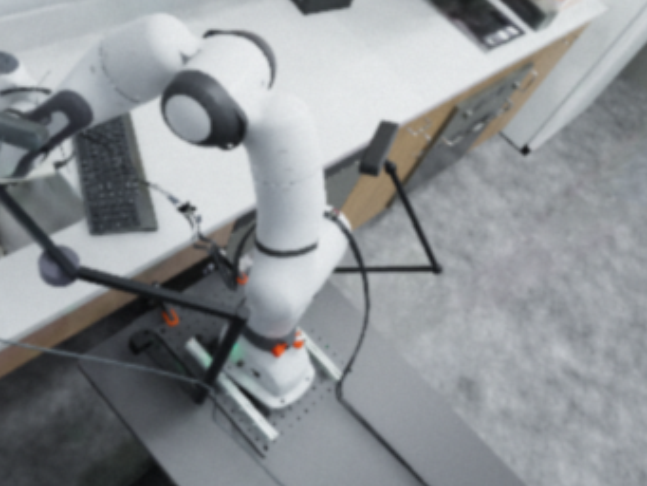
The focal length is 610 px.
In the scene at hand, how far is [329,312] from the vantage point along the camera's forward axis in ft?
4.844

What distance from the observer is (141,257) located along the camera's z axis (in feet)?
4.035

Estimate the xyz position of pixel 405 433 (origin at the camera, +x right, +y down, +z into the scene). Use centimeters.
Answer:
(18.1, 44.2, 136.1)

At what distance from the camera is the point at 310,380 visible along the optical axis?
51.04 inches

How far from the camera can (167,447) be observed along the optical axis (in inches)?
45.65

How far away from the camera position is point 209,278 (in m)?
1.411

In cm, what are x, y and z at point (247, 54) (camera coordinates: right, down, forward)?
(-11.0, -26.2, 87.2)

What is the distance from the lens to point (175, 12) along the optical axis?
1.713 m

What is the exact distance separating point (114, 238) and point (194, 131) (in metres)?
0.509

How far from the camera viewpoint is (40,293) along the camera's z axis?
111.1 centimetres

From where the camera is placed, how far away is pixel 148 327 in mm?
1287

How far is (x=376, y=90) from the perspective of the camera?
1836 mm

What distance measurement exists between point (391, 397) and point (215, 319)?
1.470ft

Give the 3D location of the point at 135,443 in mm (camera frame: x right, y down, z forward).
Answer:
(-590, 633, 1840)
